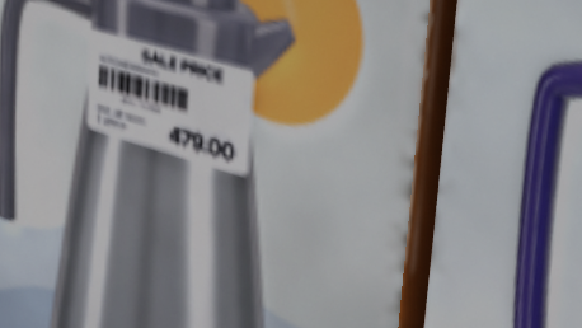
the spot at (502, 55) distance from viewpoint: 341 mm
lens-to-spot at (328, 164) distance: 372 mm
depth reading for the spot at (163, 112): 397 mm
camera depth of the spot at (308, 315): 385 mm
point-to-point distance the spot at (308, 315)–the spot at (502, 55): 81 mm
depth at the spot at (478, 129): 348 mm
distance from camera to the spot at (34, 168): 428 mm
